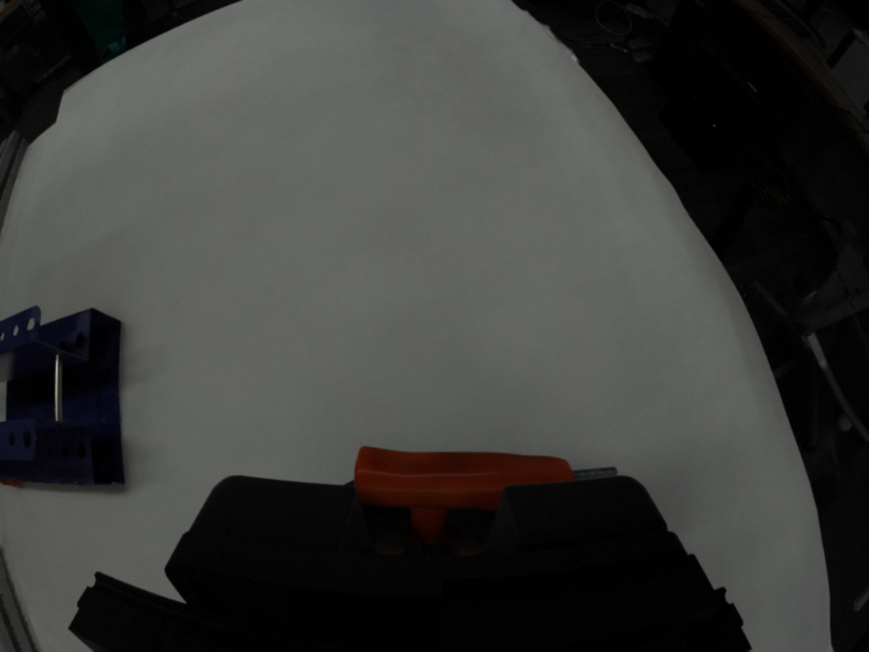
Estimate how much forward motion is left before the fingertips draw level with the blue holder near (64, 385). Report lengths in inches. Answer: Roughly 3.5 inches ahead of the tips.
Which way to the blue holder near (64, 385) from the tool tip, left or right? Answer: left
